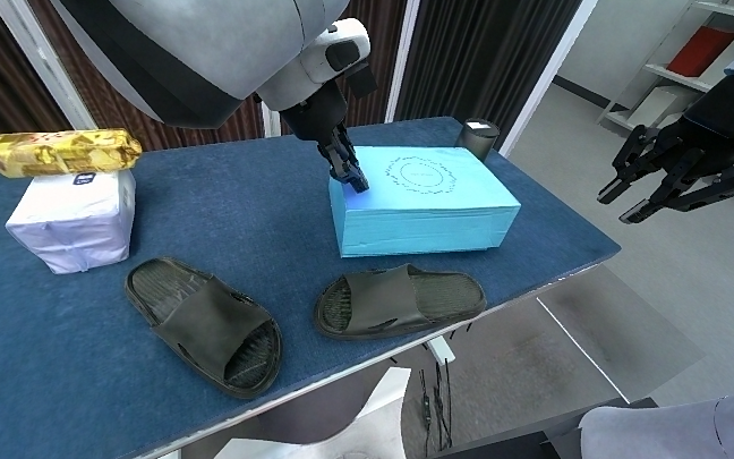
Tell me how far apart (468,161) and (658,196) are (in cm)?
26.7

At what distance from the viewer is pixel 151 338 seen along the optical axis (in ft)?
1.195

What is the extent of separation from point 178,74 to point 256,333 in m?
0.328

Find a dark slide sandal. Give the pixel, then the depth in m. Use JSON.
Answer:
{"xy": [424, 297], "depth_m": 0.456}

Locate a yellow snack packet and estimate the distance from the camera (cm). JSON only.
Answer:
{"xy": [54, 150], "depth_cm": 38.6}

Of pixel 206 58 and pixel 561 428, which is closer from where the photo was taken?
pixel 206 58

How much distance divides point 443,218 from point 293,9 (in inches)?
13.59

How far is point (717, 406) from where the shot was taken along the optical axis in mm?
263

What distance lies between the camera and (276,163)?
2.157ft

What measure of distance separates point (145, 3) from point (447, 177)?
0.461 meters

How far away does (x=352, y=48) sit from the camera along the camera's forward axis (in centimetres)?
27.1

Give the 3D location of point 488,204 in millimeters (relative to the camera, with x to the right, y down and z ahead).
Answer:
(188, -39, 461)

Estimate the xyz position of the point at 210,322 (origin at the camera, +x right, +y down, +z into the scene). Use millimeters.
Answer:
(-193, 114, 335)

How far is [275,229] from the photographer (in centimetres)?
52.3

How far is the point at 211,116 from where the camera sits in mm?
176

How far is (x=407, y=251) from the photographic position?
1.588 ft

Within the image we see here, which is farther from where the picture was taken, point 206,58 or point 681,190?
point 681,190

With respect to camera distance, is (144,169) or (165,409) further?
(144,169)

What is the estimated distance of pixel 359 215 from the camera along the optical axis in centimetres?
41.8

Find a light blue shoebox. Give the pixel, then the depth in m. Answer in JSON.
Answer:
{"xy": [399, 202], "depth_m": 0.437}
